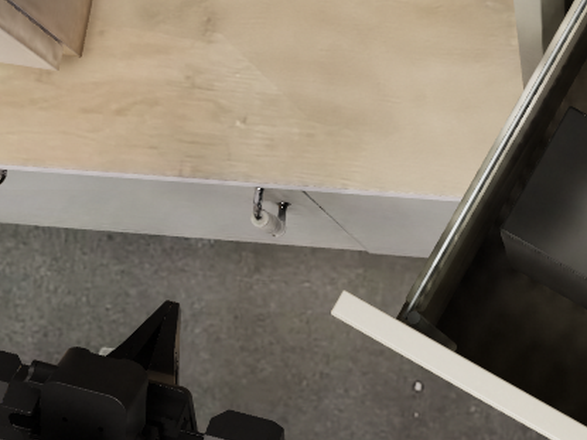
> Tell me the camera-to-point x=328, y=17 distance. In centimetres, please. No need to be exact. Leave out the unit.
141
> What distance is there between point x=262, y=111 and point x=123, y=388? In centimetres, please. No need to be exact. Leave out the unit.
52
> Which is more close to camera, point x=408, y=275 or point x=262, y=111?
point x=262, y=111
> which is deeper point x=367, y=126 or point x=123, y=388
point x=367, y=126
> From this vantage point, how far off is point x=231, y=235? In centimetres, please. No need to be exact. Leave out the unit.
213
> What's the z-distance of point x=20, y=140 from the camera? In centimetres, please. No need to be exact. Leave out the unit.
144
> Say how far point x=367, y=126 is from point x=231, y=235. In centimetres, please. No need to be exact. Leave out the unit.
75
